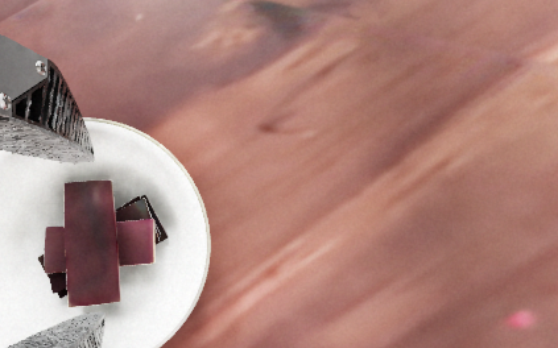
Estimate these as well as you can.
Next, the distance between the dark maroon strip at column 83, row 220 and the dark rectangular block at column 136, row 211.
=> ~2.5 cm
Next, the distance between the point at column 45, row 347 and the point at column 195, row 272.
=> ~6.6 cm
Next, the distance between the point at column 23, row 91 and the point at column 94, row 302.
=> ~11.3 cm
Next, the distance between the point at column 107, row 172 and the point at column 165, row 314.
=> ~7.9 cm
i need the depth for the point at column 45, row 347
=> ~14.2 cm
